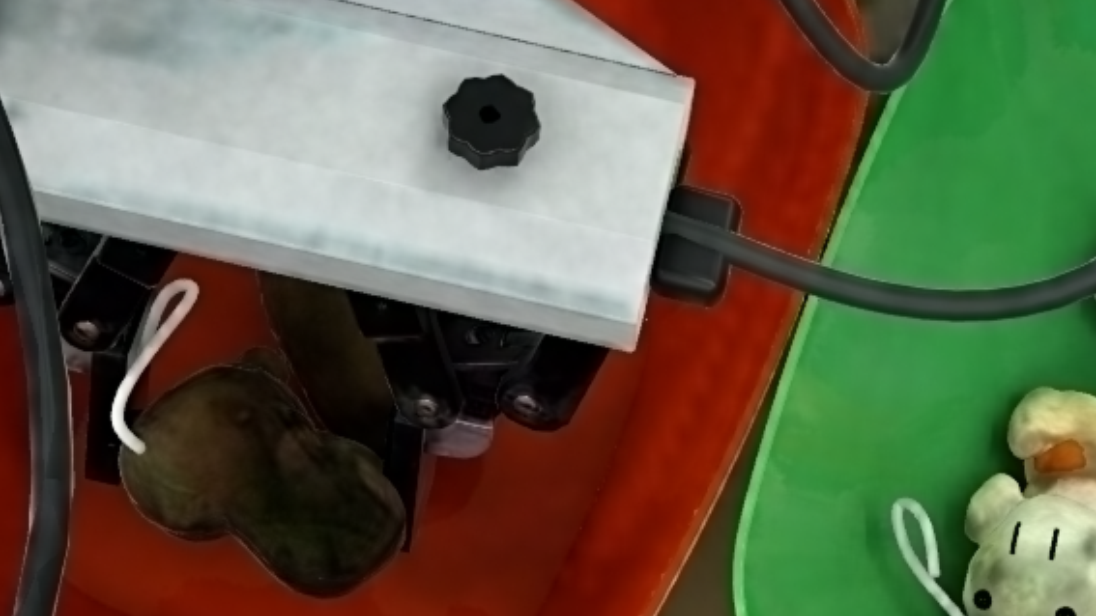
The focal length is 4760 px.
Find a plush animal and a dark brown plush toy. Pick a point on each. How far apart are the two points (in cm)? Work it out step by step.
Plush animal: at (1040, 589), depth ≈ 87.0 cm
Dark brown plush toy: at (246, 435), depth ≈ 87.7 cm
Offset across the image ≈ 14.9 cm
Depth offset = 87.7 - 87.0 = 0.7 cm
Straight-line distance = √(offset across the image² + depth offset²) = √(14.9² + 0.7²) = 14.9 cm
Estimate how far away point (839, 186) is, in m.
0.875
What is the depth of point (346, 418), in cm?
92.8
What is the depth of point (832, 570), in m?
0.871
